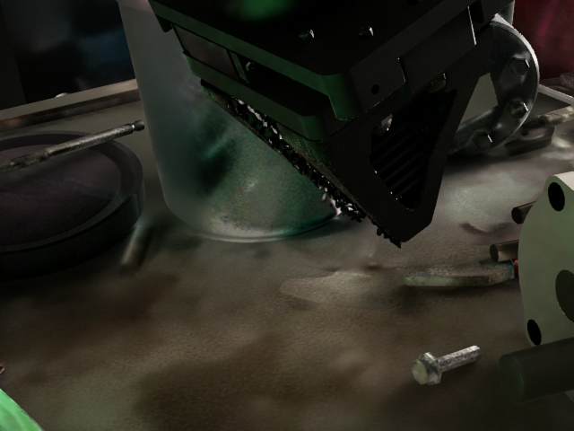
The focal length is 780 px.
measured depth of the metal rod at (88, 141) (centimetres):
45.0
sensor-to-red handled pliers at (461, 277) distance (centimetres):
34.8
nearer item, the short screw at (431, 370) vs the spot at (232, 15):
spot at (232, 15)
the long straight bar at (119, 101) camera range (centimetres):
55.1
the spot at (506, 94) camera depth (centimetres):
44.1
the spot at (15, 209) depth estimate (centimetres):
41.1
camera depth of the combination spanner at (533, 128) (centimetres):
46.4
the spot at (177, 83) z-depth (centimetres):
35.3
